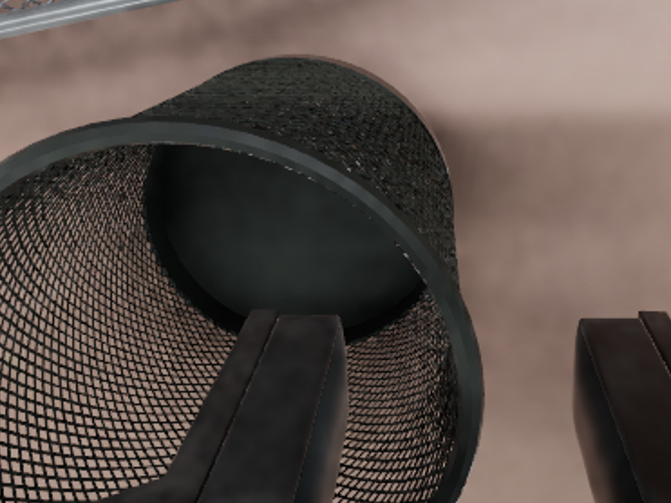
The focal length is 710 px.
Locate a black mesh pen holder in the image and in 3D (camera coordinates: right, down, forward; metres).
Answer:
(272,156), at (-0.008, -0.013, 0.099)

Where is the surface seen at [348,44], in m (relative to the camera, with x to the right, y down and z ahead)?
(0.003, -0.056, 0.186)

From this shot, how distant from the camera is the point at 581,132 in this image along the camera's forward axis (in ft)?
0.609

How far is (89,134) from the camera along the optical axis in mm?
102

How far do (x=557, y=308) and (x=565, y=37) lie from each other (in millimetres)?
80

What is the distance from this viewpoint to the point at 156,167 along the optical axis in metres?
0.201

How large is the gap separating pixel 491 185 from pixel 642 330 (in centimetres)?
8.8

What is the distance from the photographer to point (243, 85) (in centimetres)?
14.0

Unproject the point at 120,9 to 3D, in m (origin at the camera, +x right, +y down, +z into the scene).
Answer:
(-0.043, -0.049, 0.145)

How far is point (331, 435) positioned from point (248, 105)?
2.16 inches

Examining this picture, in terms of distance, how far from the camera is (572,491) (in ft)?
0.759

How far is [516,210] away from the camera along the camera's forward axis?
197 millimetres

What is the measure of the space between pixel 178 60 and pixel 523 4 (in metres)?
0.094

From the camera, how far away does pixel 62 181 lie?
0.471ft

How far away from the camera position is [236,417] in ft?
0.333
